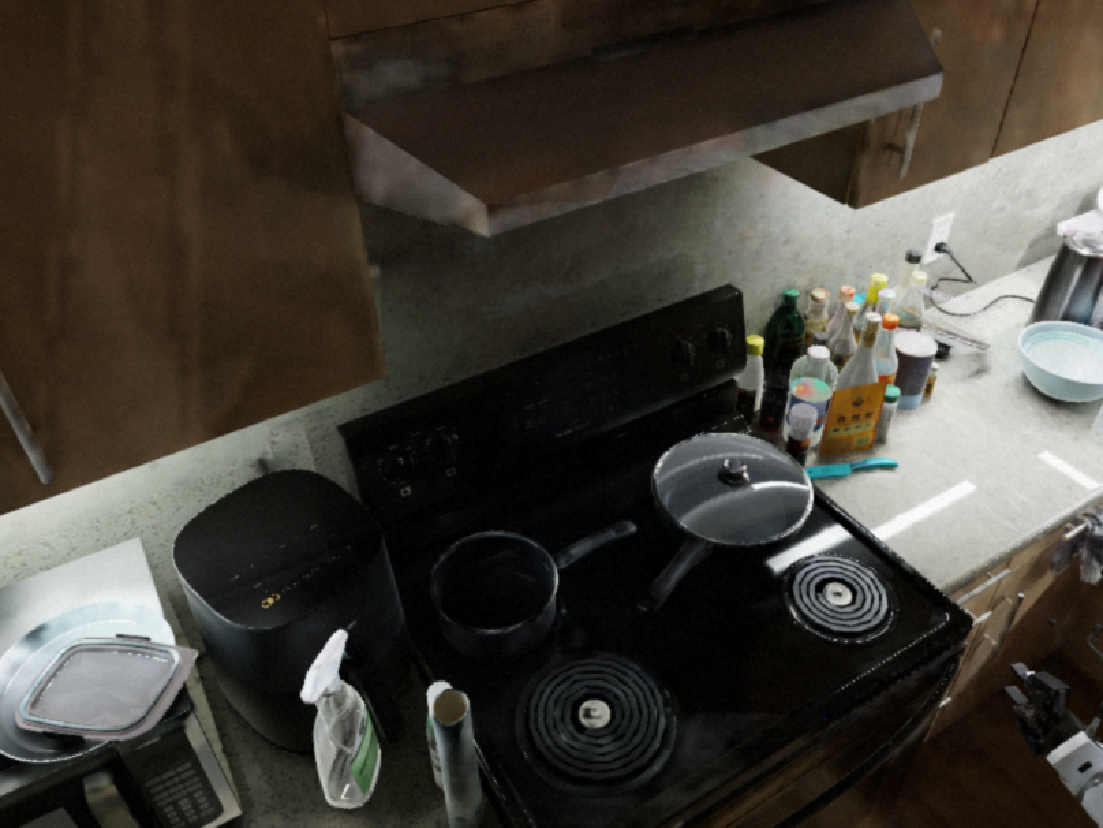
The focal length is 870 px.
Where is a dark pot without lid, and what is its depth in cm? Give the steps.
Pixel: (475, 611)
Edges: (531, 539), (539, 643)
Size in the image = √((539 − 531)² + (643 − 539)²) = 104 px
Real size ≈ 15.8 cm
Depth = focal length × real size ÷ size in the image = 870 × 15.8 ÷ 104 = 132.2 cm
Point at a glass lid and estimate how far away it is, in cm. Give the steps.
Pixel: (715, 503)
Edges: (652, 489), (811, 489)
Size in the image = 811 − 652 = 159 px
Real size ≈ 26.7 cm
Depth = focal length × real size ÷ size in the image = 870 × 26.7 ÷ 159 = 146.1 cm
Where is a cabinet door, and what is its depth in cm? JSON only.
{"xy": [1095, 34], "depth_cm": 138.2}
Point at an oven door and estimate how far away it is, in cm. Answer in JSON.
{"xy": [845, 761], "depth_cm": 136.7}
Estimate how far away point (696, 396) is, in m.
1.653
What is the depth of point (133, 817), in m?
1.006
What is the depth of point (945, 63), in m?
1.227
